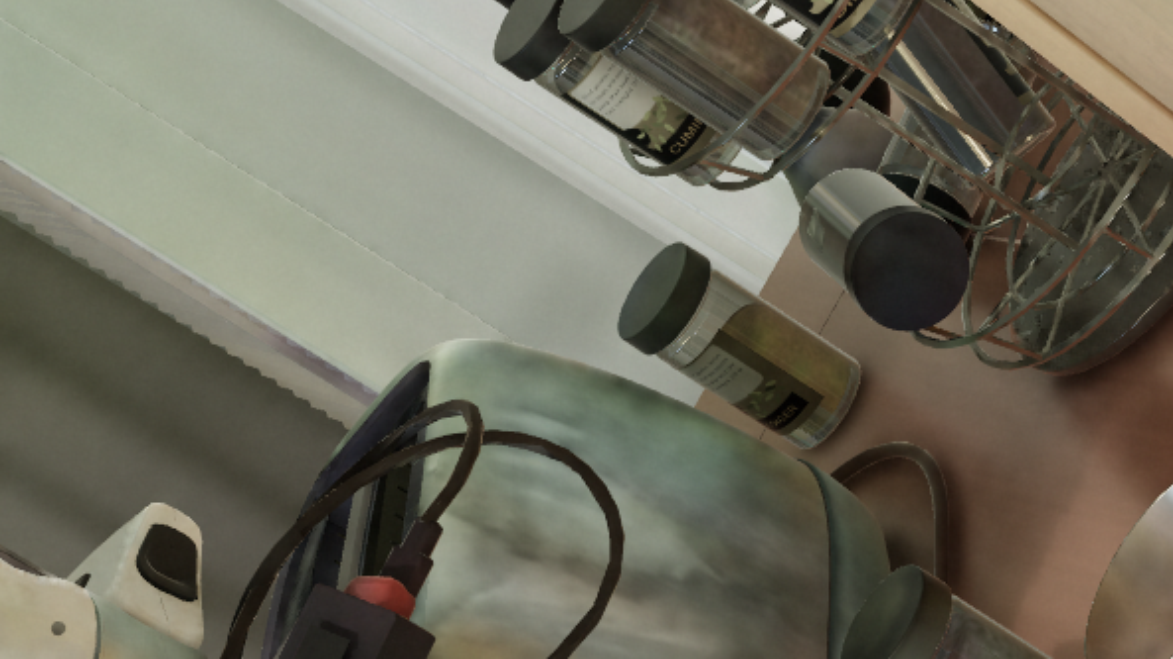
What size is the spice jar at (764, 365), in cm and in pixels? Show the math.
Actual size ≈ 9.4 cm
Opposite edges: (637, 280), (842, 417)
Size in pixels = sqrt((842 - 637)^2 + (417 - 280)^2) = 247 px
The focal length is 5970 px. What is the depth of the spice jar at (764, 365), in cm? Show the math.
Distance = focal length * actual size / size in pixels = 5970 * 9.4 / 247 = 227.2 cm
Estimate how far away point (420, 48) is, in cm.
331.1
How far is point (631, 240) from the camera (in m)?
3.645
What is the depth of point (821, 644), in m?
2.078
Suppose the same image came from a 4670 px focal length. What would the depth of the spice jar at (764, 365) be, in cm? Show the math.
Distance = focal length * actual size / size in pixels = 4670 * 9.4 / 247 = 177.7 cm
